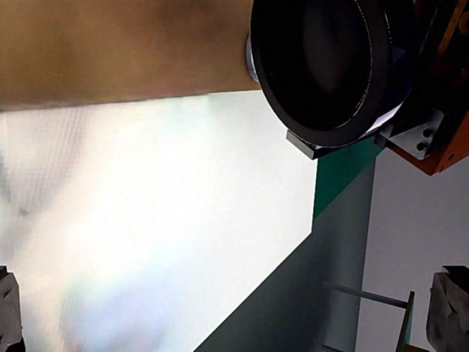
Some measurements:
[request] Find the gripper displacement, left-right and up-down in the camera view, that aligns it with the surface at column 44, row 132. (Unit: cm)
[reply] 9.0 left, 2.4 up
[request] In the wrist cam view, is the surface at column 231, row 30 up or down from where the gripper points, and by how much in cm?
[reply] 9.5 up
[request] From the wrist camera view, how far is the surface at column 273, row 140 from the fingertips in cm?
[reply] 33.9
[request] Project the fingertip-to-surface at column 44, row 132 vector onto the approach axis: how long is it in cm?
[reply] 11.4
